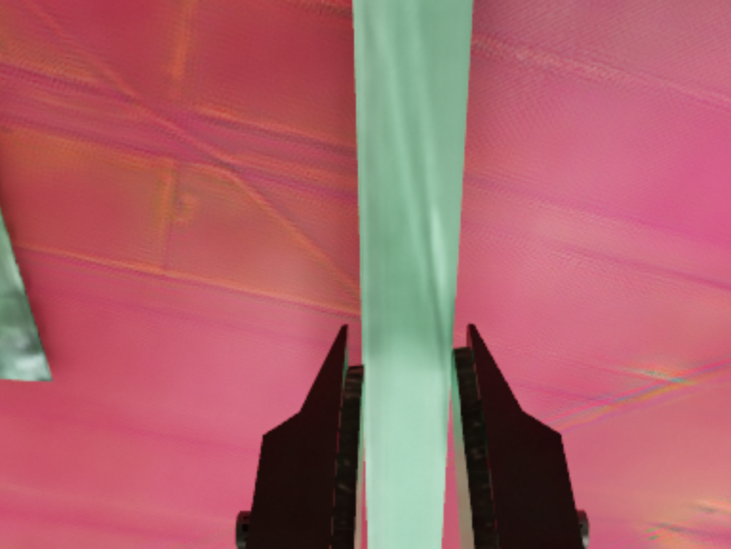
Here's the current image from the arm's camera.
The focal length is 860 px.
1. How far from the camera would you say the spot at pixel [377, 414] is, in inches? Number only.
6.7
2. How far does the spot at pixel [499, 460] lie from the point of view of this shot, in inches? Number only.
4.8
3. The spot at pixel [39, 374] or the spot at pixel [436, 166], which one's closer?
spot at pixel [436, 166]
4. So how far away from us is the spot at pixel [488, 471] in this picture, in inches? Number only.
4.8
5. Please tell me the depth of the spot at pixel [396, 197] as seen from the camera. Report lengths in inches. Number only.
5.4
